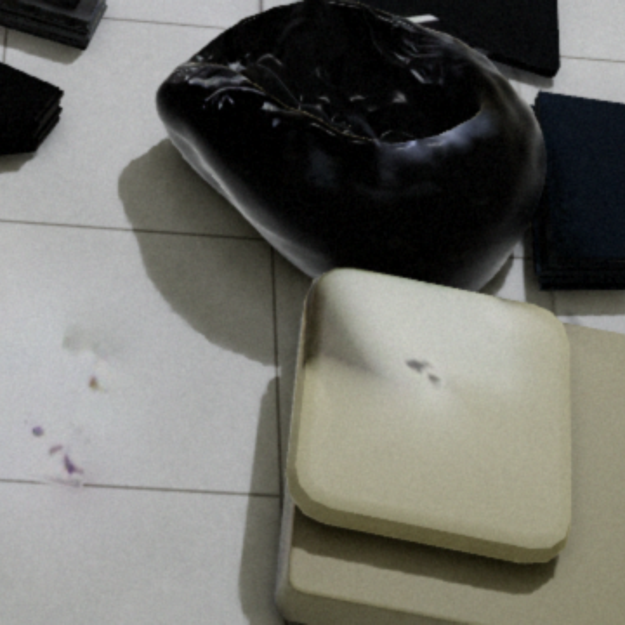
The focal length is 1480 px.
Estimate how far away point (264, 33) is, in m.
1.601
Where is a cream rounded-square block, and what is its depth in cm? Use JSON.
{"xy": [393, 379], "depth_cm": 137.2}
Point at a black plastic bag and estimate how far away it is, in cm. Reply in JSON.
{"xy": [417, 164], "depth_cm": 143.3}
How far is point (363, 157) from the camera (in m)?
1.424
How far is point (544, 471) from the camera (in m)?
1.337
